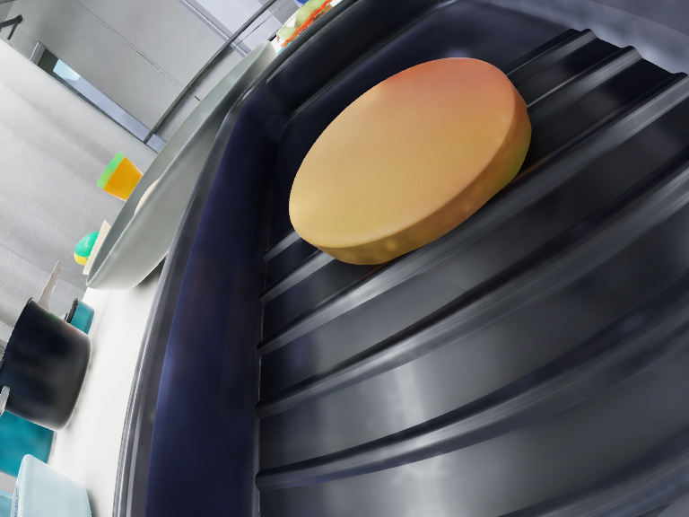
**Question:** What margin of depth does the black pot at pixel (39, 352) have over point (290, 343)? In centimetres, please.
**Answer:** 13.0 centimetres

**Question:** In the actual world, the black pot at pixel (39, 352) is how far from the toy burger patty at pixel (381, 160)? In centimetres, please.
**Answer:** 31.6 centimetres

**Question:** Give the depth of the toy burger patty at pixel (381, 160) relative to the camera. In centimetres, please.
**Answer:** 7.9 centimetres

**Question:** Which is at less depth: the toy burger lettuce at pixel (303, 13) or point (329, 36)?
**Answer:** point (329, 36)

**Question:** distance from camera to point (125, 439)? In centimetres, please.
**Answer:** 5.3 centimetres

